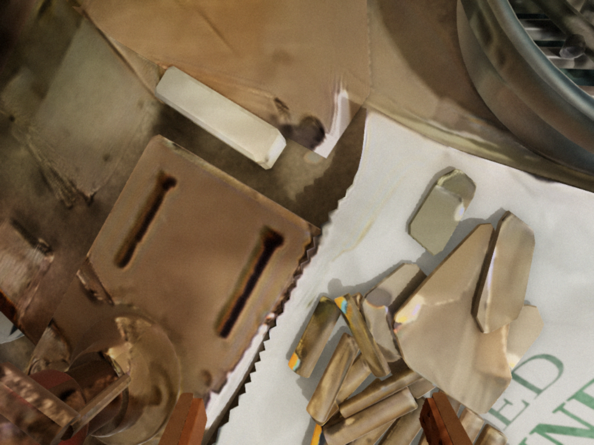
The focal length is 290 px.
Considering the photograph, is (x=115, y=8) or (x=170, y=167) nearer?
(x=170, y=167)

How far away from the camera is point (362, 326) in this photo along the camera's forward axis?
0.23 m

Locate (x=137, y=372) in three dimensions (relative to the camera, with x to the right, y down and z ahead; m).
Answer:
(-0.122, 0.115, 0.223)

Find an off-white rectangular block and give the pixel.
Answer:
(263,139)

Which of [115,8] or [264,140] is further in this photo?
[115,8]

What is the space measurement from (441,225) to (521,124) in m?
0.09

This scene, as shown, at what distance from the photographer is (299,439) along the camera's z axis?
0.25m

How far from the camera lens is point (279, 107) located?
0.955 ft

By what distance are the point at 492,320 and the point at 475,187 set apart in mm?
99

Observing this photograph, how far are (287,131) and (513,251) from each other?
0.21 meters

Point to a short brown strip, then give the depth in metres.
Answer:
(312,352), 0.245 metres

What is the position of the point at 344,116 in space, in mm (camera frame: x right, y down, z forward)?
(45, -100, 275)

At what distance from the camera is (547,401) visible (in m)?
0.22

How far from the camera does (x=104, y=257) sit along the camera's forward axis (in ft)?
0.87

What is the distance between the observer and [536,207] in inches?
8.73

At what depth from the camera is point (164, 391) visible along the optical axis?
22.8 centimetres

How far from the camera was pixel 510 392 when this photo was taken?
0.741 feet

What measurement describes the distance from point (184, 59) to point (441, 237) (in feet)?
1.05

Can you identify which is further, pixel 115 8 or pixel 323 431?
pixel 115 8
